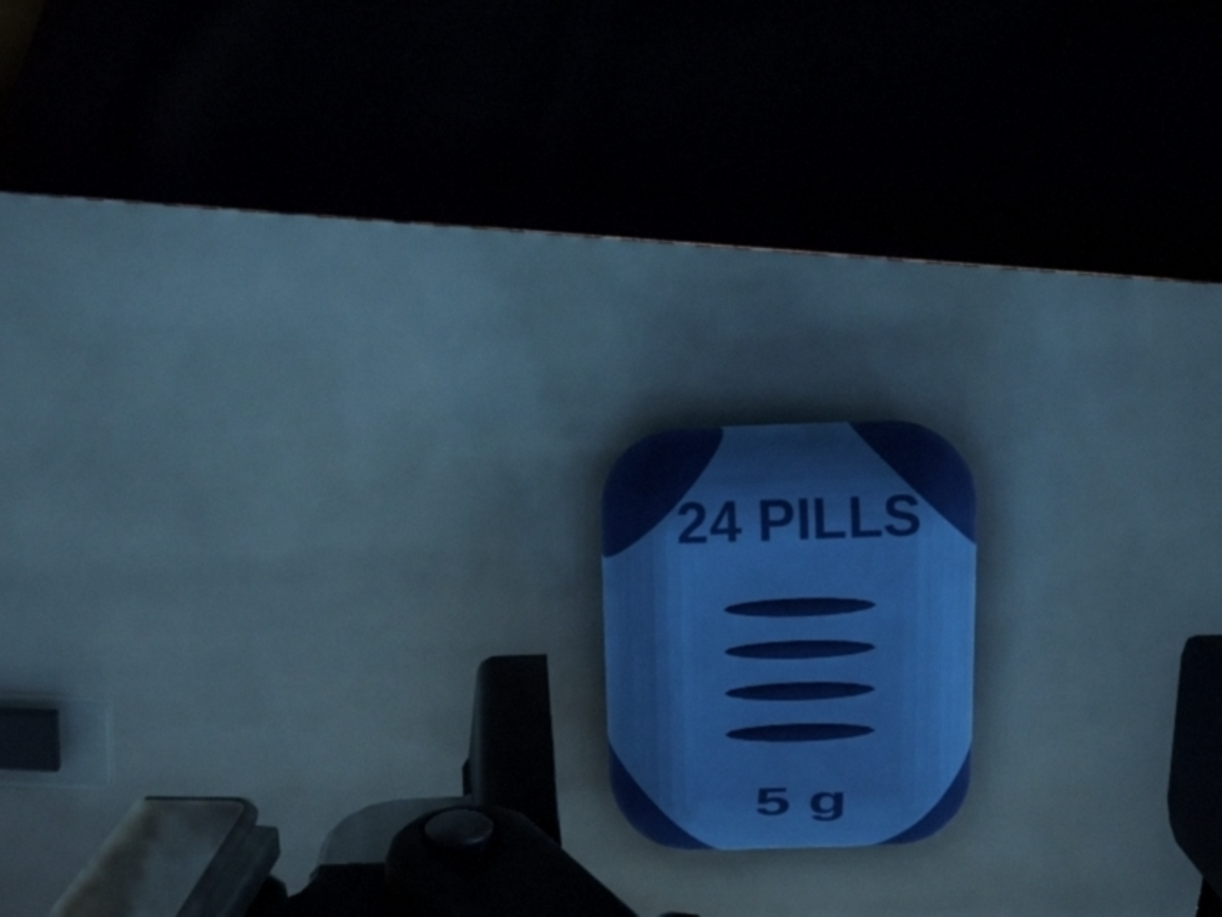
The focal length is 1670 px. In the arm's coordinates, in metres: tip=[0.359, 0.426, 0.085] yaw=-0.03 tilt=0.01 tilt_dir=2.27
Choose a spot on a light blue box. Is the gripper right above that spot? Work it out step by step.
Light blue box: pixel (780, 548)
Spot straight below the gripper: (824, 648)
Offset right in the image ≈ -0.005 m
Offset up in the image ≈ 0.012 m
Image right, in the arm's axes = (cos(yaw), sin(yaw)) = (cos(-0.03), sin(-0.03)) = (1.000, -0.030)
Image up, in the arm's axes = (-sin(yaw), cos(yaw)) = (0.030, 1.000)
Move = offset right × image right + offset up × image up = -0.005 × (1.000, -0.030) + 0.012 × (0.030, 1.000) = (-0.005, 0.012) m
Goal = tip + move = (0.359, 0.426) + (-0.005, 0.012) = (0.354, 0.438) m
Distance to move = √((-0.005)² + 0.012²) = 0.013 m
Lined up (within 0.02 m)? 0.013 < 0.02, so yes
